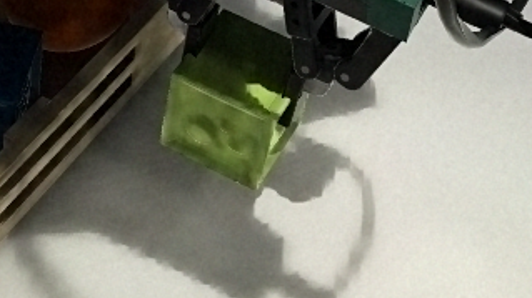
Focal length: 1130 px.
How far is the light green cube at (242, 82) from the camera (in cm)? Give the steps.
Actual size ≈ 7.3 cm
Endpoints: (202, 164), (269, 30)
Size in the image = √((269 - 202)² + (164 - 30)²) = 150 px
Distance from the camera = focal length × actual size / size in the image = 1130 × 7.3 / 150 = 55.0 cm
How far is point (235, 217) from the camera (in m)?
0.584
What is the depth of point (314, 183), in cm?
61.0
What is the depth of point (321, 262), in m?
0.573
